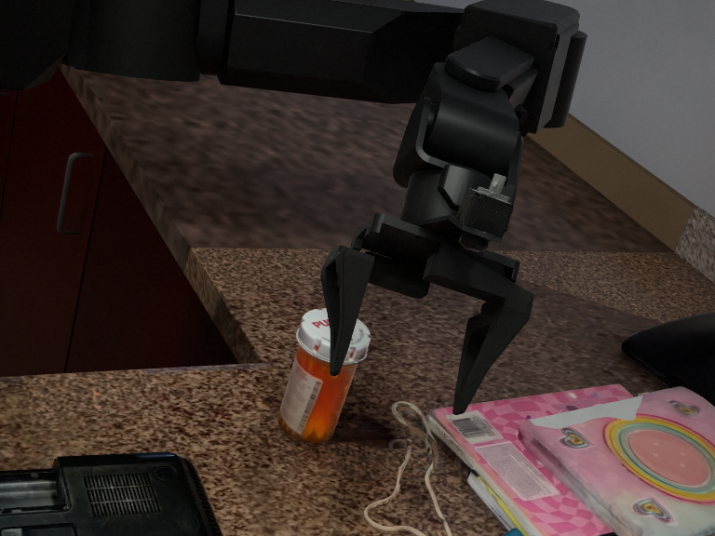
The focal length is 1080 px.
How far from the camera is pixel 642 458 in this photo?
36.16 inches

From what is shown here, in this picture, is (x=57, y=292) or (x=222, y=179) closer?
(x=222, y=179)

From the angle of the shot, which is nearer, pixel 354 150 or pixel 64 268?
pixel 354 150

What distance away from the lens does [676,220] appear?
1.458m

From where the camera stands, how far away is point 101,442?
2.642 ft

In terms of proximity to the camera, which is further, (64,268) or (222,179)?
(64,268)

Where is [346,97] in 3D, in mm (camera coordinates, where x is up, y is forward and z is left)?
(153, 971, 10)

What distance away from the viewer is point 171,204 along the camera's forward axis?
117.3cm

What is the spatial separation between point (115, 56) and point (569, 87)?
1.351 feet

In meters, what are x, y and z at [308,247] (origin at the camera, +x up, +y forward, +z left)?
(0.023, 1.175, 0.053)

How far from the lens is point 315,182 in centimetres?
132.9

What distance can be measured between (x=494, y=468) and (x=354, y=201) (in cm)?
50.9

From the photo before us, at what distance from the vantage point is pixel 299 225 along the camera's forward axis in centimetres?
121.4

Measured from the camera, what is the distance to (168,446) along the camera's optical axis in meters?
0.823

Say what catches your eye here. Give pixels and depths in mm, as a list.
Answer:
- notebook [504, 513]: 853 mm

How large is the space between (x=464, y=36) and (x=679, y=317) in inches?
21.13

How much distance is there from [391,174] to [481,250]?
794mm

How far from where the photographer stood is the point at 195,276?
108.8 centimetres
